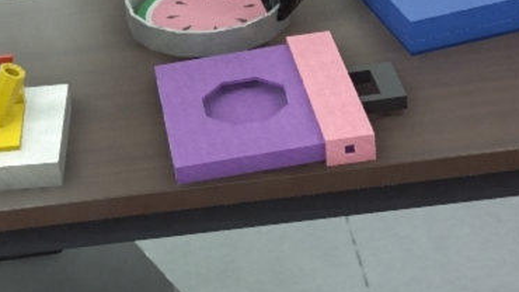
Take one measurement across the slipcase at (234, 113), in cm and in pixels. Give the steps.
Physical span ≈ 11.0 cm
Edges: (165, 125), (309, 101)
Span in the image = sqrt((309 - 165)^2 + (125 - 101)^2) = 146 px
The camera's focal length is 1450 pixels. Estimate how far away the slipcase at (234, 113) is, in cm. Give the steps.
Distance from the camera = focal length * physical span / span in the image = 1450 * 11.0 / 146 = 109.2 cm
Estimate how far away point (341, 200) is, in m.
1.069
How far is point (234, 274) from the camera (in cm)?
237.3
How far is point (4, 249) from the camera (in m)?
1.087
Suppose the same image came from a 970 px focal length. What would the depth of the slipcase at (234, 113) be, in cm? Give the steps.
Distance from the camera = focal length * physical span / span in the image = 970 * 11.0 / 146 = 73.1 cm
